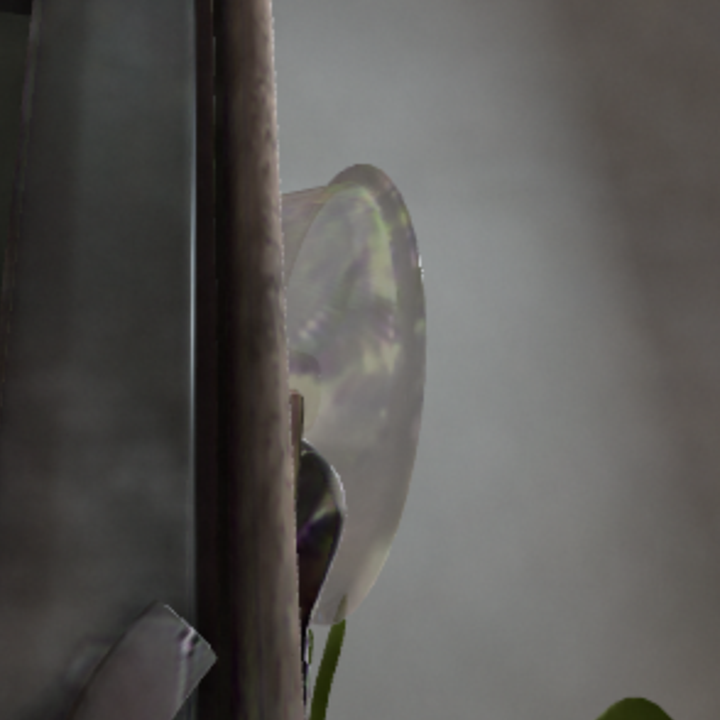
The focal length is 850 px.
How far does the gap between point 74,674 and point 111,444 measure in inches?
2.16

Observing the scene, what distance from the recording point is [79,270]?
8.56 inches

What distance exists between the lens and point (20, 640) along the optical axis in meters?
0.171

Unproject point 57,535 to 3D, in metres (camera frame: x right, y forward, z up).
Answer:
(-0.070, 0.184, -0.040)

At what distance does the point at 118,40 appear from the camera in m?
0.259

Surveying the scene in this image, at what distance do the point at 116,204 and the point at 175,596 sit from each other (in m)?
0.110

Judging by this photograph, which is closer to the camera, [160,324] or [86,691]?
[86,691]

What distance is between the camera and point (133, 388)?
0.208m

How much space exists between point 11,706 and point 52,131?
0.512ft

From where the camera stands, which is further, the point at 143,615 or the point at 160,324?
the point at 160,324

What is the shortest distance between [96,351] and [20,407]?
2.5 centimetres

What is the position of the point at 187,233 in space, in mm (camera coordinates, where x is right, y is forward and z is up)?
(-49, 235, 35)

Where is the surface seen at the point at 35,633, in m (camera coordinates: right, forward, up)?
(-0.071, 0.173, -0.060)

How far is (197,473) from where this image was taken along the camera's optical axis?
0.206m

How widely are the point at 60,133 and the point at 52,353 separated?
7.1cm

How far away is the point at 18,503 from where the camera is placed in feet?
0.603

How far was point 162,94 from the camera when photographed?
255 mm

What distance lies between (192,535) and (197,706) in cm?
3.9

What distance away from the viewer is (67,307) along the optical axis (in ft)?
0.693

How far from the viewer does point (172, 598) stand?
0.615 ft
